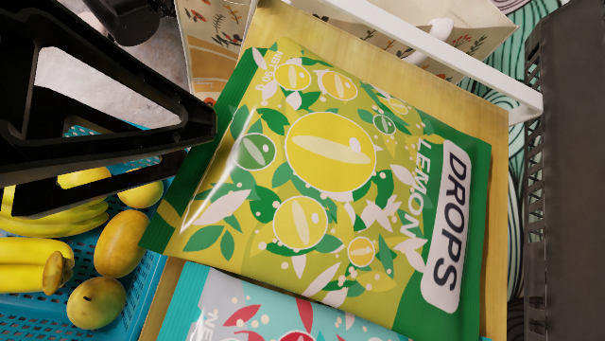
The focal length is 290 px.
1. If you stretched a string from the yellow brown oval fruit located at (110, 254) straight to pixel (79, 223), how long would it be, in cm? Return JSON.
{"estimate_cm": 6.1}
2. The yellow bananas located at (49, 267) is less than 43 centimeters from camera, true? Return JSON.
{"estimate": true}
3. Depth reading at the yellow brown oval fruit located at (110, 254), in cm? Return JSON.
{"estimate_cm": 34.1}
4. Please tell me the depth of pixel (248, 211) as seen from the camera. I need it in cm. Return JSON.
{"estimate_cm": 12.1}
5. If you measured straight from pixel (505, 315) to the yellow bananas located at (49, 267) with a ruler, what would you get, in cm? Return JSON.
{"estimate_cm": 37.7}
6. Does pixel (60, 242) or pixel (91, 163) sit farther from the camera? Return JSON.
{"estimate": "pixel (60, 242)"}
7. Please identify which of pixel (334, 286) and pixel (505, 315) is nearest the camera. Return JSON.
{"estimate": "pixel (334, 286)"}
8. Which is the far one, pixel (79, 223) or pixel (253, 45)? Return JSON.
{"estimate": "pixel (79, 223)"}
